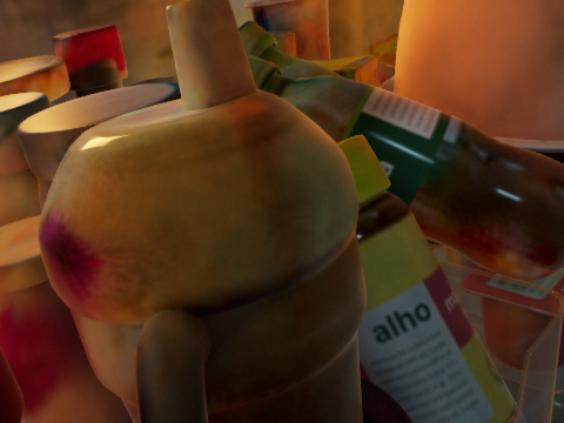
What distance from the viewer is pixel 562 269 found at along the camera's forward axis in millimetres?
264

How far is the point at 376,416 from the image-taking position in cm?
17.8

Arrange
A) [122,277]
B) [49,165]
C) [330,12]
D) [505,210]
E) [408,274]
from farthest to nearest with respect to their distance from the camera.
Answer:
[330,12] > [505,210] > [408,274] > [49,165] > [122,277]

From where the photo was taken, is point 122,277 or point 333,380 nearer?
point 122,277

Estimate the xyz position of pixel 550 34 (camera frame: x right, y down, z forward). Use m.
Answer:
(0.106, -0.070, 0.238)

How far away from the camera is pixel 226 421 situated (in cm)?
12.6

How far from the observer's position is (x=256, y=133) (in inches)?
4.67

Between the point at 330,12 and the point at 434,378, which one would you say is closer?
the point at 434,378

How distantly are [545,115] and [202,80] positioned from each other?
17.6 cm

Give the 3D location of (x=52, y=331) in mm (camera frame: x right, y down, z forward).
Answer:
(-62, 33, 155)

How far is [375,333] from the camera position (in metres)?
0.20

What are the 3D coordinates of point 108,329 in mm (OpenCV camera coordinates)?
(-36, 25, 120)

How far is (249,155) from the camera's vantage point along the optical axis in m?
0.12

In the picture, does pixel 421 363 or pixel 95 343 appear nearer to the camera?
pixel 95 343

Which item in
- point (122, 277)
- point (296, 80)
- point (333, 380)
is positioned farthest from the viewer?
point (296, 80)

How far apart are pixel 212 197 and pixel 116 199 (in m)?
0.02

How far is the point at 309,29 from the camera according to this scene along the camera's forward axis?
0.42m

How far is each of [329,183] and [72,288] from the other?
0.06 m

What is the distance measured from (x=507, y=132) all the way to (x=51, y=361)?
0.672 ft

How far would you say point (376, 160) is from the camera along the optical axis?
8.22 inches

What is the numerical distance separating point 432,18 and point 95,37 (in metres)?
0.17

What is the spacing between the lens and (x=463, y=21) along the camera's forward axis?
0.26 metres

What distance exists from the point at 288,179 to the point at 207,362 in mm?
40
